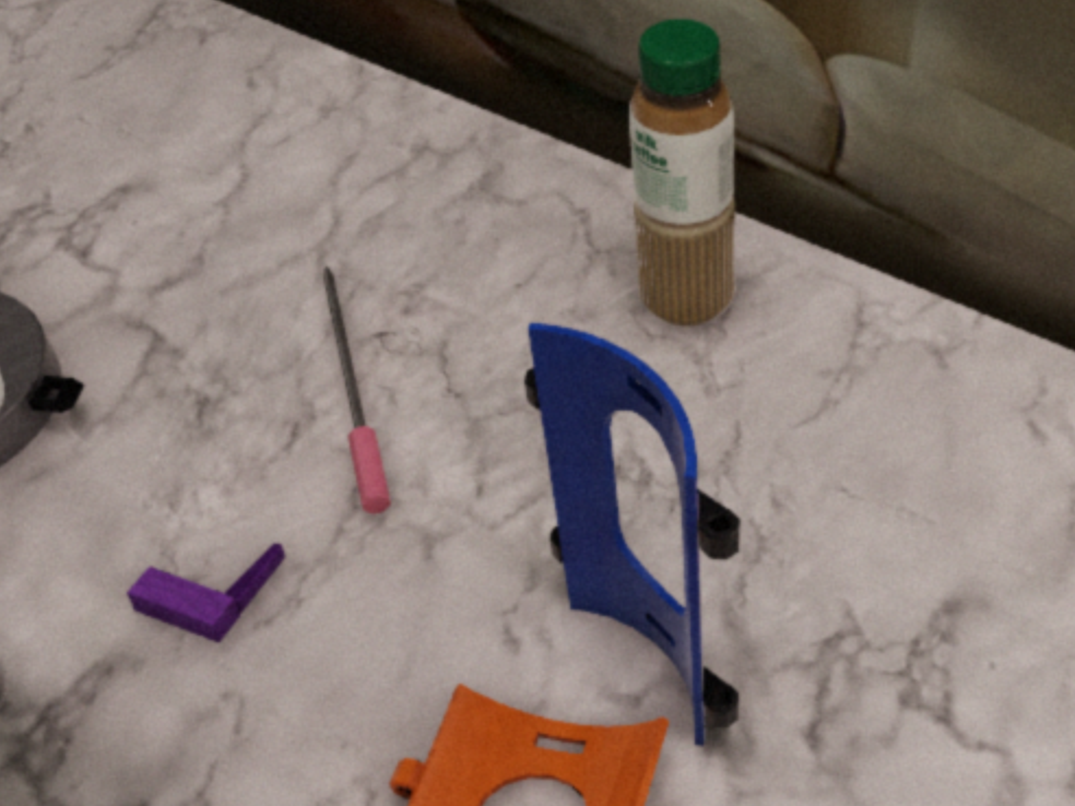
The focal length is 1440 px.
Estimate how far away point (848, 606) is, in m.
0.678
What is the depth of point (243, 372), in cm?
78.8
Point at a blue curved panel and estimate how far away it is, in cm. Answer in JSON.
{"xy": [588, 544], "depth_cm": 63.6}
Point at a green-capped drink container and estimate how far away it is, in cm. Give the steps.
Position in the image: (676, 73)
Endpoints: (634, 174), (734, 172)
Size in pixels = √((734 − 634)² + (174 − 172)²) = 100 px
True size ≈ 5.1 cm
Distance from the camera = focal length × true size ÷ size in pixels = 1440 × 5.1 ÷ 100 = 73.4 cm
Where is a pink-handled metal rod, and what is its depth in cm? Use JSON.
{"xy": [363, 446], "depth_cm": 73.1}
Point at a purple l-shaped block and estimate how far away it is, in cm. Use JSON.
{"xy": [210, 621], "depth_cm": 66.2}
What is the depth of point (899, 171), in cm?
103.8
